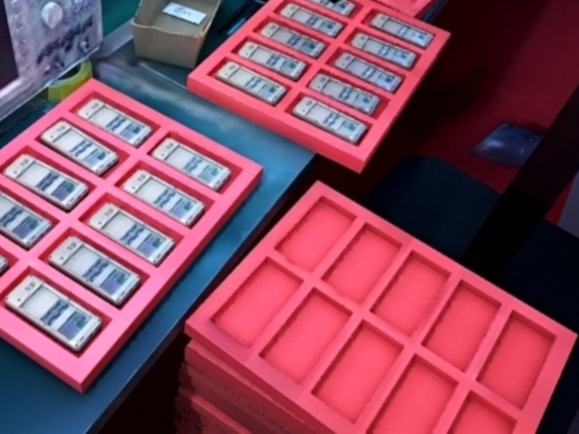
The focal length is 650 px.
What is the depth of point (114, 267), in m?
0.81
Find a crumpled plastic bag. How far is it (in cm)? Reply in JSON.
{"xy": [505, 136], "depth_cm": 207.3}
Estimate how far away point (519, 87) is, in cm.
230.0
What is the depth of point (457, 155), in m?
2.05
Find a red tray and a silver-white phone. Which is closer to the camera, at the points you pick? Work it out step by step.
Red tray: pixel (296, 93), depth ≈ 104.1 cm
Silver-white phone: pixel (116, 230), depth ≈ 84.3 cm
Depths: 84.3 < 104.1
Answer: silver-white phone
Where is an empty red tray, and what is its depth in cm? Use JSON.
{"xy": [302, 303], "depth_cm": 84.6}
